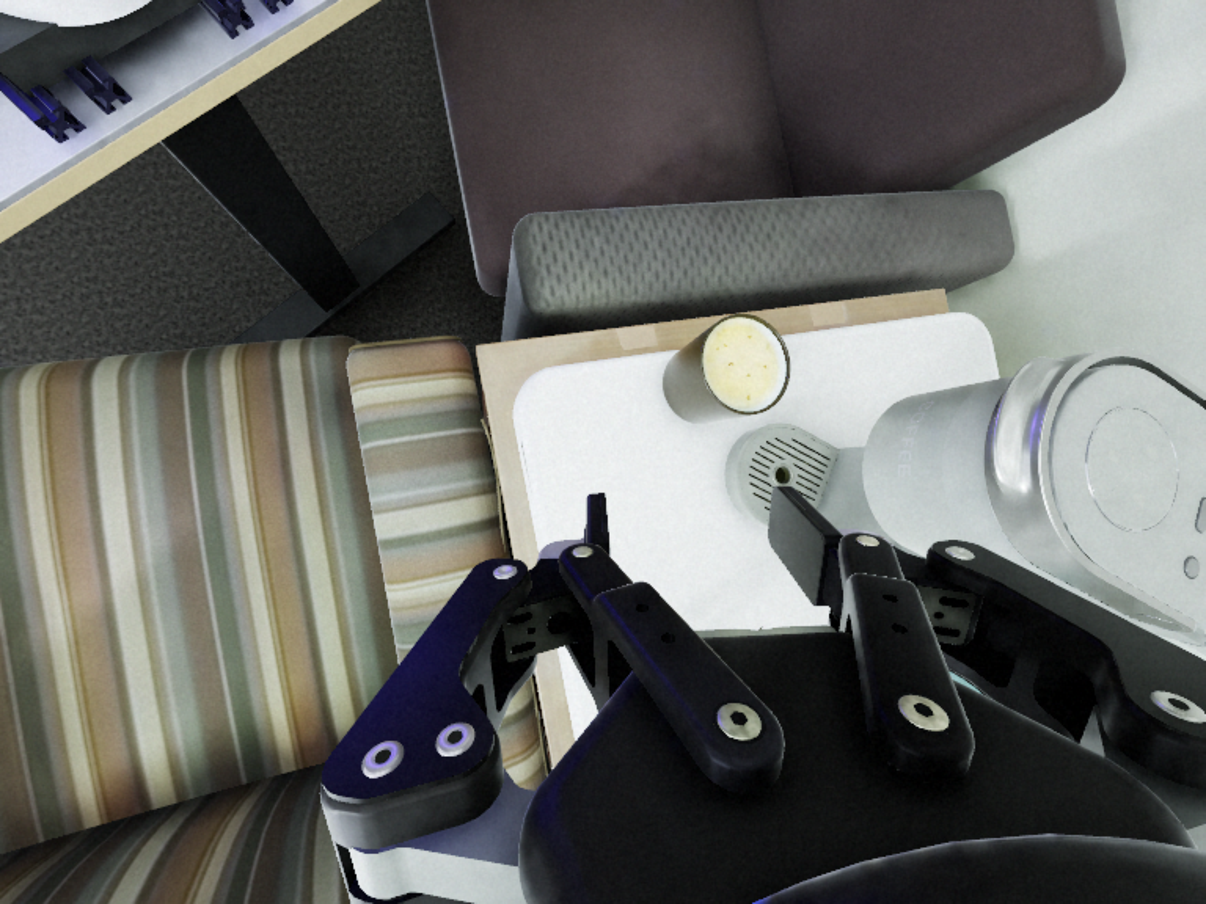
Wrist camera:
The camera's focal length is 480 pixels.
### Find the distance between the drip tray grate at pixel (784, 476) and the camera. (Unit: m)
0.505 m

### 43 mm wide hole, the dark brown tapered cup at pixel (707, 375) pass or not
no

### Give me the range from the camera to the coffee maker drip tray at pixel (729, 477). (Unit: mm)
492 mm

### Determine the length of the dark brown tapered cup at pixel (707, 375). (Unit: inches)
4.7 in

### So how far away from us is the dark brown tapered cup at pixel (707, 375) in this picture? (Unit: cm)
40.7 cm

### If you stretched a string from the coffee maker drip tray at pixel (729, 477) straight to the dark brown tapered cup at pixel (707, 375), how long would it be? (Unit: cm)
13.2 cm

